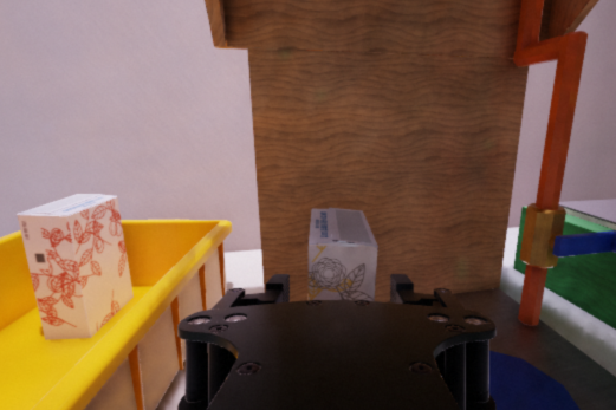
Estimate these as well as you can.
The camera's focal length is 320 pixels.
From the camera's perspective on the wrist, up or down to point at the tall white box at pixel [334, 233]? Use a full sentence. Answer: In the wrist camera image, pointing straight at the tall white box at pixel [334, 233] requires the gripper to move up.
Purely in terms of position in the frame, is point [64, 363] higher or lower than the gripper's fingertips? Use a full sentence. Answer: In the frame, point [64, 363] appears lower than the gripper's fingertips.
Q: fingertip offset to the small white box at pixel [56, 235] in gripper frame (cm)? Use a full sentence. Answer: Seen from the gripper's frame, the fingertips reach the small white box at pixel [56, 235] by moving 20.3 cm left, 2.0 cm up and 7.0 cm forward.
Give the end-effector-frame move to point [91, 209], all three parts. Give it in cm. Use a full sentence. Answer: Relative to the gripper's fingertips, point [91, 209] is positioned 19.4 cm left, 3.8 cm up and 9.2 cm forward.
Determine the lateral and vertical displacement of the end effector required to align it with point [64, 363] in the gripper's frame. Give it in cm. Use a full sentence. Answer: The planar move that aligns the end effector with point [64, 363] is 19.3 cm left and 6.8 cm down.
